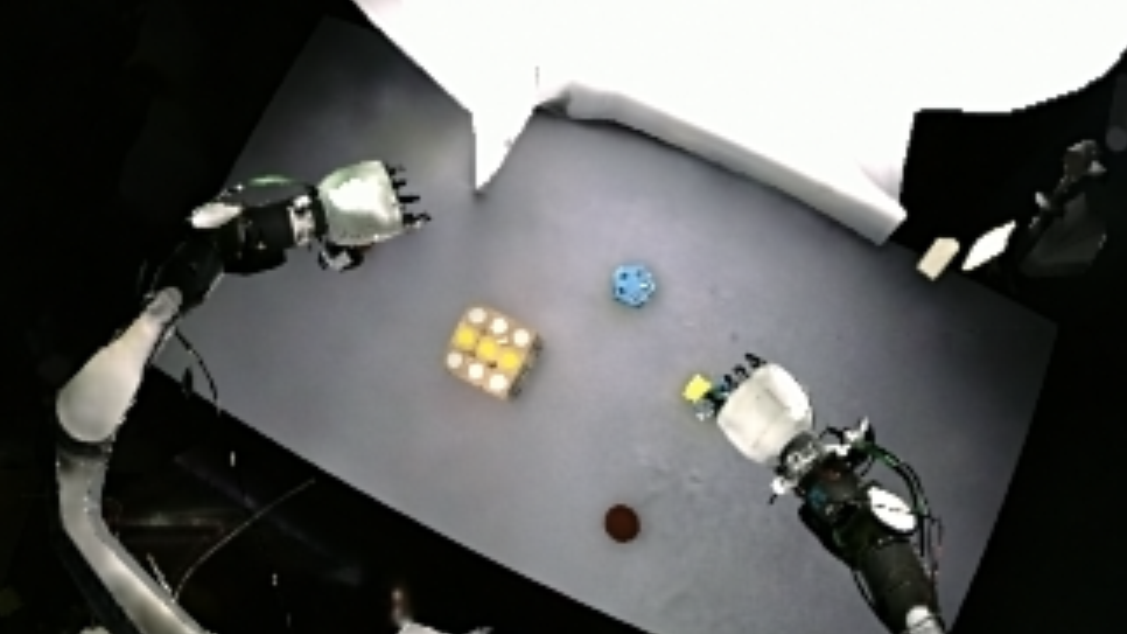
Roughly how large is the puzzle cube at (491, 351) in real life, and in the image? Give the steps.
True size ≈ 10.7 cm
Edge pixels: (455, 333), (531, 371)
Apparent size = √((531 − 455)² + (371 − 333)²) = 85 px
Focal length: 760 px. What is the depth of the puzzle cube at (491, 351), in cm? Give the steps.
Distance = focal length × true size / apparent size = 760 × 10.7 / 85 = 95.7 cm
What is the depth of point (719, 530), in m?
0.90
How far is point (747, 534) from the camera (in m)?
0.90
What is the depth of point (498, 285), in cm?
99.0
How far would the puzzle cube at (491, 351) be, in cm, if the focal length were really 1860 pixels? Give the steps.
Distance = focal length × true size / apparent size = 1860 × 10.7 / 85 = 234.1 cm
